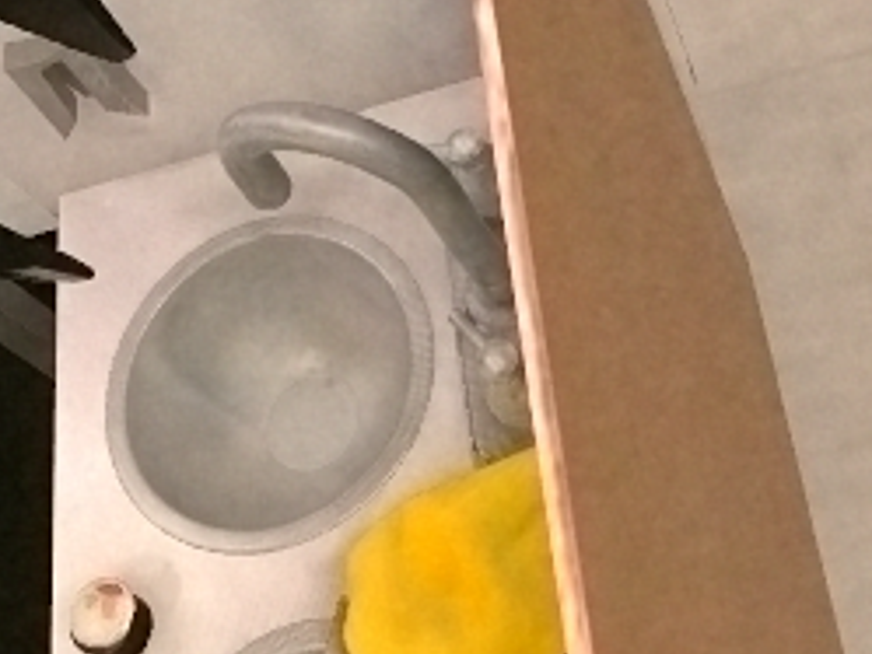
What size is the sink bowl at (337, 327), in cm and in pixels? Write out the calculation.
Actual size ≈ 16.3 cm
Edge pixels: (140, 513), (398, 255)
Size in pixels = √((398 - 140)² + (513 - 255)²) = 365 px
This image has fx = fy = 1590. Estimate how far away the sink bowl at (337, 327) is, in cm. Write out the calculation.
Distance from the camera = focal length × actual size / size in pixels = 1590 × 16.3 / 365 = 71.0 cm
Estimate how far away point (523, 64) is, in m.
0.408
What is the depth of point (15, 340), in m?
1.157
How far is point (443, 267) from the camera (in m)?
0.713
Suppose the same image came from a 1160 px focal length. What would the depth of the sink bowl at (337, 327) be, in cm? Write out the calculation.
Distance from the camera = focal length × actual size / size in pixels = 1160 × 16.3 / 365 = 51.8 cm
